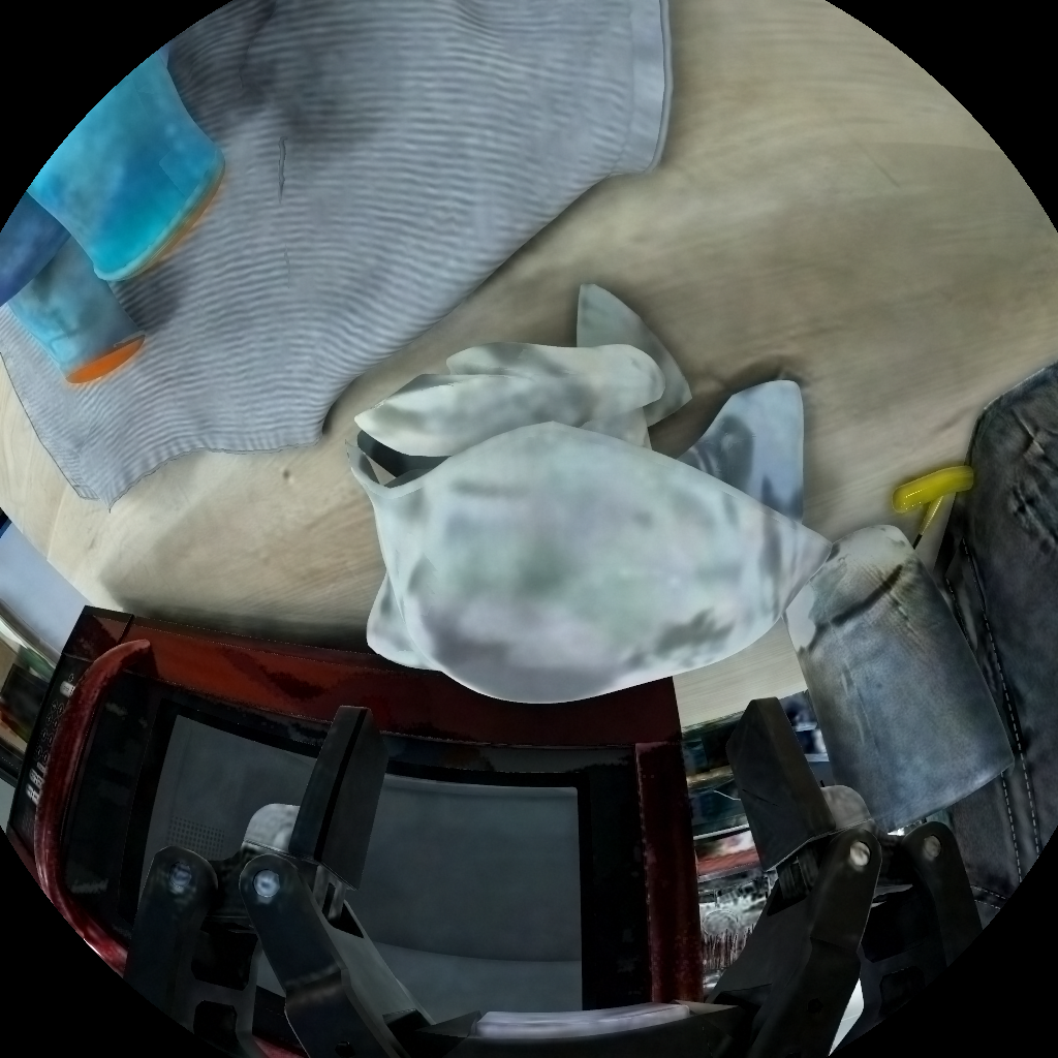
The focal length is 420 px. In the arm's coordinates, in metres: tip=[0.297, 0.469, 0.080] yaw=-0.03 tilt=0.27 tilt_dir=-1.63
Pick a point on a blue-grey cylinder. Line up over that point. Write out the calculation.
Blue-grey cylinder: pixel (913, 678)
Spot straight below the gripper: (559, 654)
Error right in the picture ≈ 0.165 m
Error up in the picture ≈ -0.037 m
Picture right, in the arm's axes = (cos(yaw), sin(yaw)) = (cos(-0.03), sin(-0.03)) = (1.000, -0.030)
Picture up, in the arm's axes = (-sin(yaw), cos(yaw)) = (0.030, 1.000)
Move = error right × picture right + error up × picture up = 0.165 × (1.000, -0.030) + (-0.037) × (0.030, 1.000) = (0.164, -0.042) m
Target = tip + move = (0.297, 0.469) + (0.164, -0.042) = (0.461, 0.427) m
Distance to move = √(0.164² + (-0.042)²) = 0.169 m
Lined up to begin with (within 0.02 m)? 0.169 ≥ 0.02, so no
